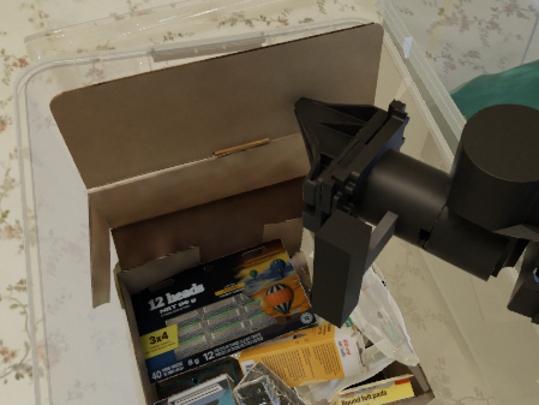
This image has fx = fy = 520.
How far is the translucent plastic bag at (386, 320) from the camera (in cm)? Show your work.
Physical size: about 4.7 cm
Opposite edges: (365, 335), (400, 311)
Apparent size = sqrt((400 - 365)^2 + (335 - 311)^2) = 42 px
Distance = focal length * physical size / apparent size = 520 * 4.7 / 42 = 58.2 cm
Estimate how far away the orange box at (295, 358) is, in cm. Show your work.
Physical size: about 13.9 cm
Opposite edges: (242, 370), (364, 344)
Apparent size = sqrt((364 - 242)^2 + (370 - 344)^2) = 125 px
Distance = focal length * physical size / apparent size = 520 * 13.9 / 125 = 57.8 cm
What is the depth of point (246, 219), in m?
0.708
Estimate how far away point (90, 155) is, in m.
0.410
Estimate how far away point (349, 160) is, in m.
0.363
